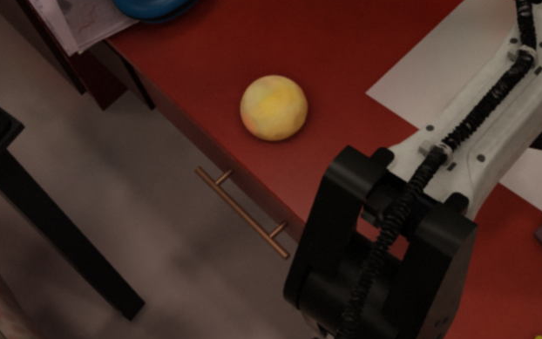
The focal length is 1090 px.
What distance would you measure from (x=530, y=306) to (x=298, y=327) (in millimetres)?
870

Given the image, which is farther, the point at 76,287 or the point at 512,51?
the point at 76,287

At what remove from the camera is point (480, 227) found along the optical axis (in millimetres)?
1088

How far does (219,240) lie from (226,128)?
80.8 cm

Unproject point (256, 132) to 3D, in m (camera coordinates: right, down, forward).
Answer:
(-0.015, -0.039, 1.163)

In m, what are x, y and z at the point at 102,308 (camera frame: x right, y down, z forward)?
(-0.305, 0.250, 1.962)

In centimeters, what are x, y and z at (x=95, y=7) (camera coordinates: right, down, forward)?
(-20.7, -19.1, 127.5)

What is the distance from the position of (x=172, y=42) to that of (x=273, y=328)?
77.3 centimetres

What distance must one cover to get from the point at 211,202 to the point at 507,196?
3.216 feet

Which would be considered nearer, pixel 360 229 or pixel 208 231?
pixel 360 229

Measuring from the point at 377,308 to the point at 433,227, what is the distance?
0.071 m

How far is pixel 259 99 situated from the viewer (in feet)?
3.789

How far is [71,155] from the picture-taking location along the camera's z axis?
211.1 centimetres

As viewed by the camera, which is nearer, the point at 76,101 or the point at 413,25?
the point at 413,25

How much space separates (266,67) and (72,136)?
99.4 cm

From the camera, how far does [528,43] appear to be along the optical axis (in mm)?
673

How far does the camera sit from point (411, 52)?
1.185 metres

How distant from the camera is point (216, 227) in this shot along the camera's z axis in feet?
6.523

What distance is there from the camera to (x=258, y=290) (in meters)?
1.922

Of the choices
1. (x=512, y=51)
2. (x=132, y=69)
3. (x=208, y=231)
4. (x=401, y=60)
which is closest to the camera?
(x=512, y=51)

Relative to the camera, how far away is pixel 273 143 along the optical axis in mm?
1171

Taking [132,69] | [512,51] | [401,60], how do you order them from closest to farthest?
[512,51], [401,60], [132,69]

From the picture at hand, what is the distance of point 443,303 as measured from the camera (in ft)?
2.087
